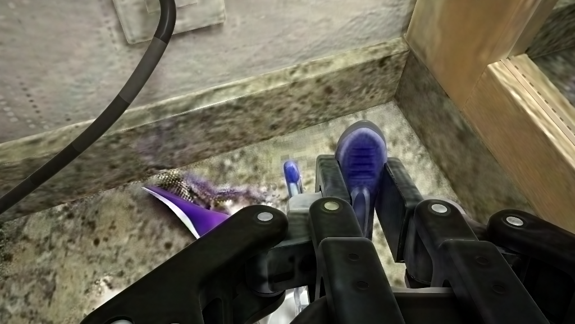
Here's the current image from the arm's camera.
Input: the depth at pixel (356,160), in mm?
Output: 158 mm
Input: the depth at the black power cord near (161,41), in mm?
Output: 233 mm
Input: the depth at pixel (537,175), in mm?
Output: 321 mm
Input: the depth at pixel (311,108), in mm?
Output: 445 mm
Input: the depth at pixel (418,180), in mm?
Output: 442 mm
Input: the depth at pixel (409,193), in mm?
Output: 140 mm
